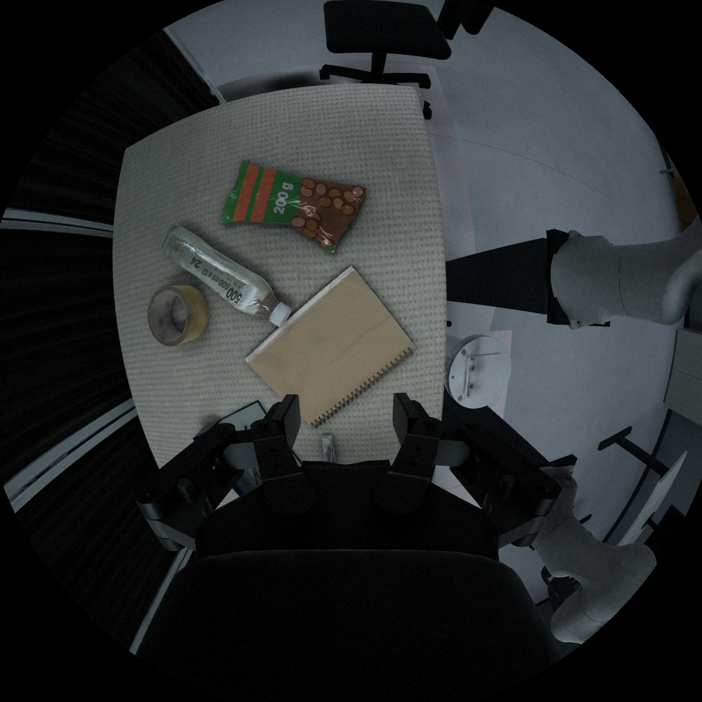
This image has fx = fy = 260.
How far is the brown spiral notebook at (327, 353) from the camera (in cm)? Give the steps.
True span: about 20.3 cm
Edges: (278, 394), (384, 307)
Apparent span = sqrt((384 - 278)^2 + (394 - 307)^2) = 137 px
Distance from the camera = focal length * true span / apparent span = 260 * 20.3 / 137 = 38.5 cm
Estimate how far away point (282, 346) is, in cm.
36.0
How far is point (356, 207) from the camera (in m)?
0.316
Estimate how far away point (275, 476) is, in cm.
6.6
